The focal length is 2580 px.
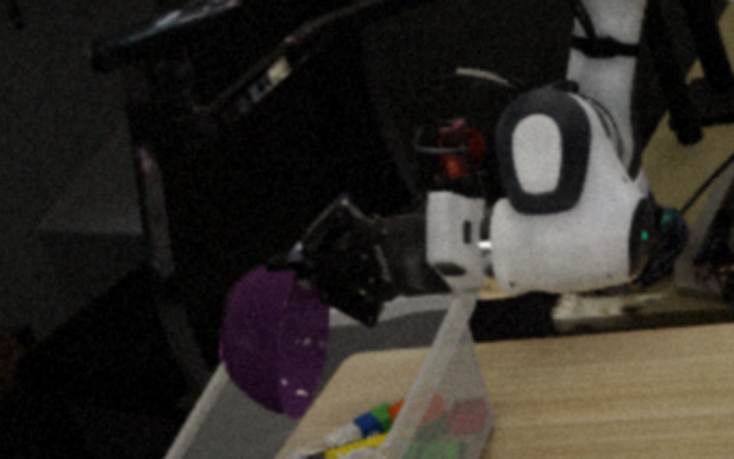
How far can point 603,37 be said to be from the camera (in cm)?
234.3

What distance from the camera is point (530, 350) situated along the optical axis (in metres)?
2.658

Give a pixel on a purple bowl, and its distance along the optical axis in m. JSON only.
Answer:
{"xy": [265, 369], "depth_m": 2.349}

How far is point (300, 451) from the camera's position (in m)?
2.598

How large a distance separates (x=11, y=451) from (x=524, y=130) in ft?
7.232

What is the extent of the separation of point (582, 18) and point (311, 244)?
0.321m

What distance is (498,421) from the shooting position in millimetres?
2552

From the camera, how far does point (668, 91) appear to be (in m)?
3.070

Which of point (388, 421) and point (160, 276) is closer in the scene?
point (388, 421)

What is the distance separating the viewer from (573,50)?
2.365 meters

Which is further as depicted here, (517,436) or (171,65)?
(171,65)

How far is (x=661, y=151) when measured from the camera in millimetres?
3106

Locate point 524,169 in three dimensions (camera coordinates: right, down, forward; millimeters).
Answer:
(136, -52, 2239)

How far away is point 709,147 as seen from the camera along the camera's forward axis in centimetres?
307.4

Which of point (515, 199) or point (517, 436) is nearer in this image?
point (515, 199)

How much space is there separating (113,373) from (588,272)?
1.721 m

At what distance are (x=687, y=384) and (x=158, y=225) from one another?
1221 millimetres

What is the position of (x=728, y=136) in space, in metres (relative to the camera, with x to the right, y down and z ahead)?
(0.433, -0.111, 3.082)
